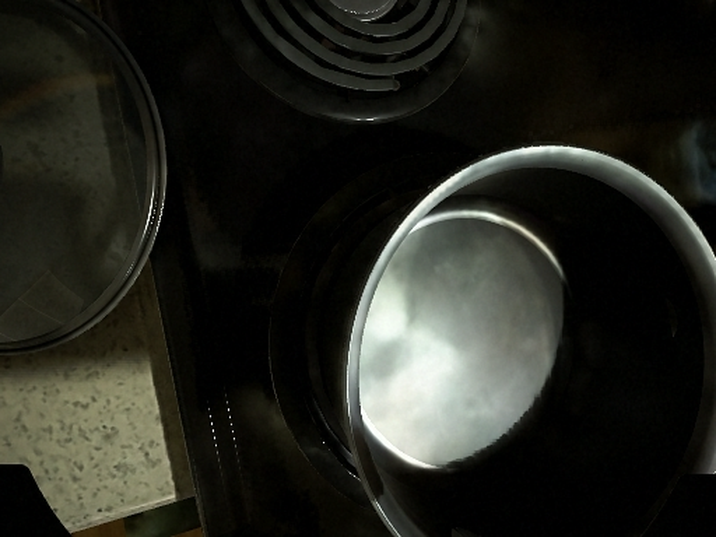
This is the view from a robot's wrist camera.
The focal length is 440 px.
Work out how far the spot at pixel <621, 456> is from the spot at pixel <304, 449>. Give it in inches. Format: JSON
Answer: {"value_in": 6.9}
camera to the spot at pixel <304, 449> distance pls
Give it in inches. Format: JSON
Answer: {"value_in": 10.0}
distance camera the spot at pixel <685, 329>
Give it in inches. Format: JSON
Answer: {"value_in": 9.1}
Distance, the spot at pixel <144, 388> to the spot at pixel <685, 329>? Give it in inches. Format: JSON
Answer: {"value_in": 12.4}
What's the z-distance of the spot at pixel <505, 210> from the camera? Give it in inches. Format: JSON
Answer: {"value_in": 10.9}
